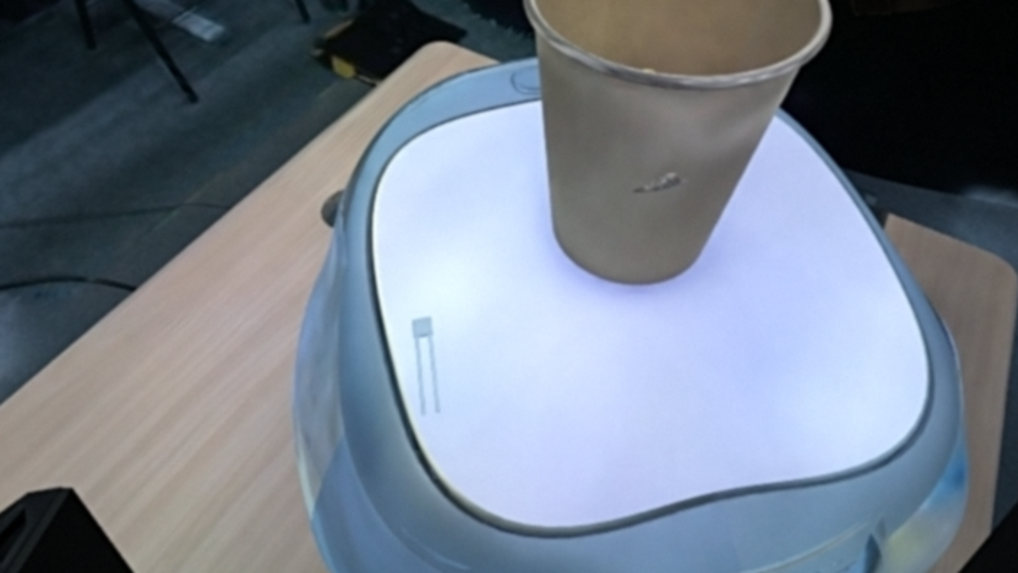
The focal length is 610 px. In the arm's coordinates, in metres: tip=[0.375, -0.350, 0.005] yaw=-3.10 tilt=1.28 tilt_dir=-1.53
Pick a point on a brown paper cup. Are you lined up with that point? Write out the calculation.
Brown paper cup: pixel (606, 12)
Where the gripper would land if it went straight down: (530, 511)
Gap right in the picture ≈ 0.023 m
Gap up in the picture ≈ 0.119 m
Picture right, in the arm's axes = (cos(yaw), sin(yaw)) = (cos(-3.10), sin(-3.10)) = (-0.999, -0.042)
Picture up, in the arm's axes = (-sin(yaw), cos(yaw)) = (0.042, -0.999)
Move = gap right * picture right + gap up * picture up = 0.023 * (-0.999, -0.042) + 0.119 * (0.042, -0.999) = (-0.018, -0.120) m
Target = tip + move = (0.375, -0.350) + (-0.018, -0.120) = (0.357, -0.470) m
Length of the move = sqrt((-0.018)^2 + (-0.120)^2) = 0.121 m
Lined up (within 0.02 m)? 0.121 >= 0.02, so no
